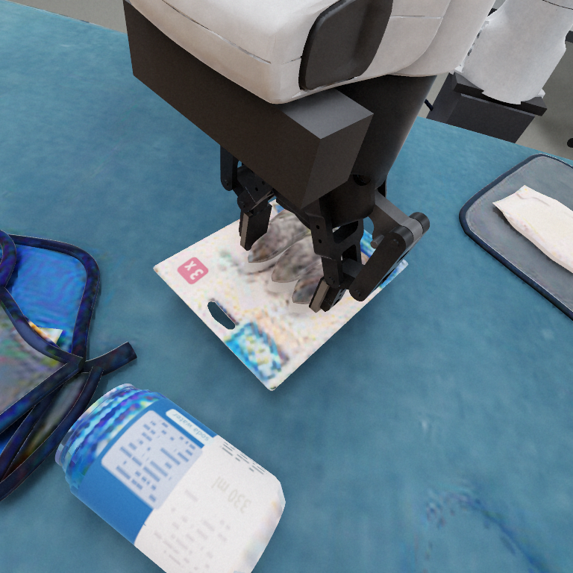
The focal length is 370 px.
Let me know the depth of the surface at (180, 83). No need to be exact.
Close to 5 in.

If you measured straight from the white packet seen at (548, 226) to the surface at (351, 192) with a ruler, what would you get? No need to be exact.
Best guess: 14 in.

Which of the white packet seen at (548, 226) and the surface at (351, 192) is the camera farther from?
The white packet seen at (548, 226), by depth.

I'm wondering how far the surface at (180, 83) is from the surface at (162, 268). No need to be exact.
Roughly 7 in.

Give the depth of the surface at (415, 100) relative to the camera. No need to be exact.
About 6 in from the camera.

Between the surface at (161, 556) and the surface at (162, 268), which is at greater depth?
Probably the surface at (162, 268).

Tell me the distance from the viewpoint to the surface at (386, 240). No need to be exact.
Roughly 7 in from the viewpoint.

Report the depth value at the surface at (514, 134). No need to be exact.
Approximately 28 in.

